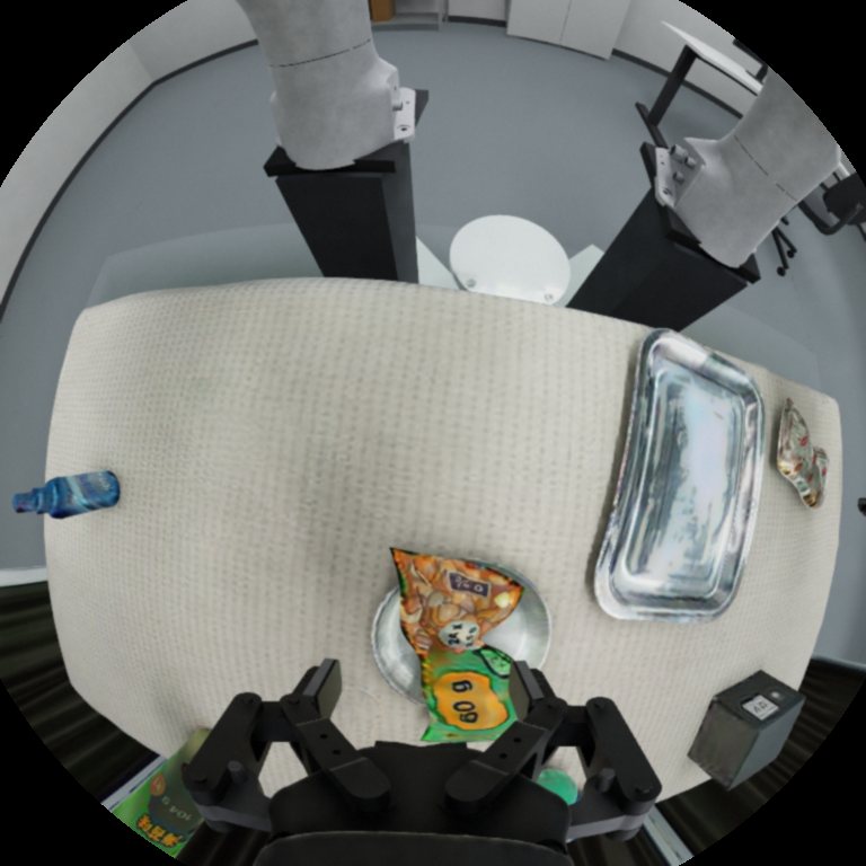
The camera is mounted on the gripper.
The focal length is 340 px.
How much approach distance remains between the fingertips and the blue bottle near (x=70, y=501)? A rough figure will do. ~4 centimeters
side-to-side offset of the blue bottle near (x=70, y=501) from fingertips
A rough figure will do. left 34 centimeters
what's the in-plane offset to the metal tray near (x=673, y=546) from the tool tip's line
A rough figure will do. right 23 centimeters, up 3 centimeters
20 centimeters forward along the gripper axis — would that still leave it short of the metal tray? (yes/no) no
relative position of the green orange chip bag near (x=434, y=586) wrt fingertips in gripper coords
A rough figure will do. right 1 centimeter, up 3 centimeters, forward 7 centimeters
